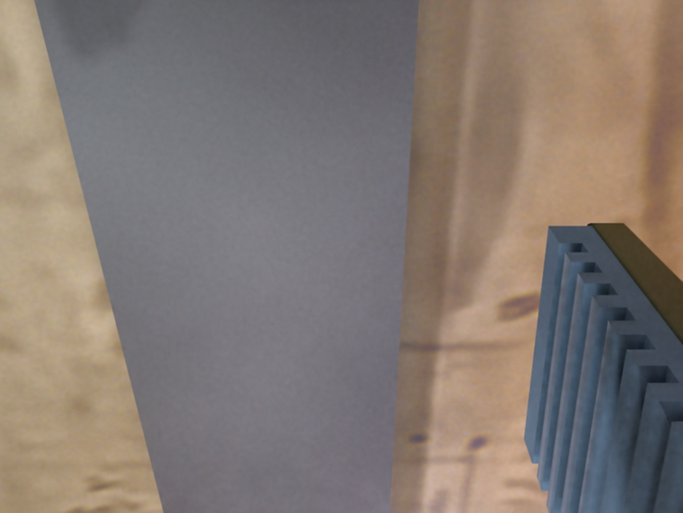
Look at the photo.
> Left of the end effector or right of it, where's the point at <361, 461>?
right
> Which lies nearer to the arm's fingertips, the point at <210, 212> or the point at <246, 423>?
point at <210, 212>
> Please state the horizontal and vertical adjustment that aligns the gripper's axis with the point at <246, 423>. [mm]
left 5 / down 51
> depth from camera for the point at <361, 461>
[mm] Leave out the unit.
158
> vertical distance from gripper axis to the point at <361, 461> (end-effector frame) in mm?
down 62
